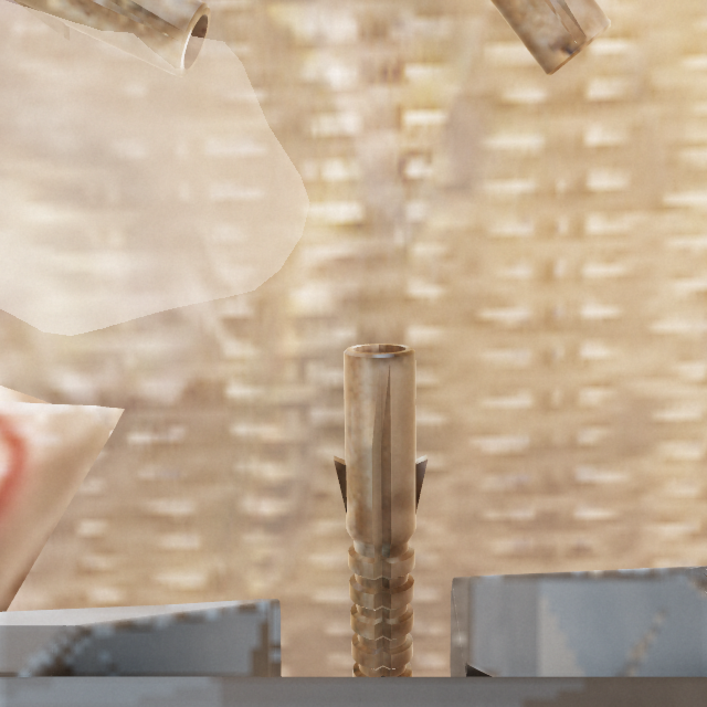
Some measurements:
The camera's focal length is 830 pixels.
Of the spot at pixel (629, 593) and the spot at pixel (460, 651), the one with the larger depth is the spot at pixel (460, 651).
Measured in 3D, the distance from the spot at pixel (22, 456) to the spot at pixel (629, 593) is 0.07 m.
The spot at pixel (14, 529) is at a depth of 0.09 m.
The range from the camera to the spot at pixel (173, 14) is 0.10 m.
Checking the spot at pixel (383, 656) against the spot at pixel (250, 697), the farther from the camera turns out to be the spot at pixel (383, 656).
